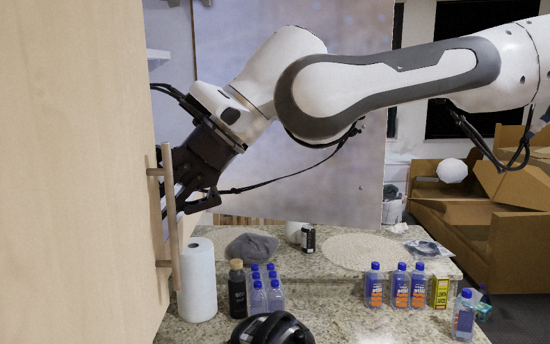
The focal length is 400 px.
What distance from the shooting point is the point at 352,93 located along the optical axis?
0.447m

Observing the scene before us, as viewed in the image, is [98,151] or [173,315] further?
[173,315]

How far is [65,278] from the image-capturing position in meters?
0.292

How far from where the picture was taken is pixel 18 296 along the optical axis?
0.237 meters

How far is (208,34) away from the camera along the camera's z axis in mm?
845

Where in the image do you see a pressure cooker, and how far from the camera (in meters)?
[288, 342], 0.996 meters

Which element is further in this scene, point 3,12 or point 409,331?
point 409,331

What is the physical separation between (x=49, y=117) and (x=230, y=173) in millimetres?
643

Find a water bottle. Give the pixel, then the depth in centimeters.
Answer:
[461,310], 135.7 centimeters

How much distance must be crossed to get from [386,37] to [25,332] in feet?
2.356

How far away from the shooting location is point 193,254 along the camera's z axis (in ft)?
4.592

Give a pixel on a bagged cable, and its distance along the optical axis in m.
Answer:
(424, 252), 1.725 m

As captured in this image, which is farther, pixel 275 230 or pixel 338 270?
pixel 275 230

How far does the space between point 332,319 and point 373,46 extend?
108.5cm

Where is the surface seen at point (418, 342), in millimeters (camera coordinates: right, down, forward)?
(488, 583, 1382)

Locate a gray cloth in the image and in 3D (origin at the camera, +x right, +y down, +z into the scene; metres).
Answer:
(263, 250), at (-0.052, 0.333, 1.676)

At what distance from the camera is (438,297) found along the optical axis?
1553 millimetres

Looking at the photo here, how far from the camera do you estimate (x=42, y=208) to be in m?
0.264

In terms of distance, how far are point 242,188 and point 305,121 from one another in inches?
9.62

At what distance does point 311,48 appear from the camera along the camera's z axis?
0.548 meters

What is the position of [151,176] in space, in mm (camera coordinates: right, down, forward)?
(-161, 6, 504)
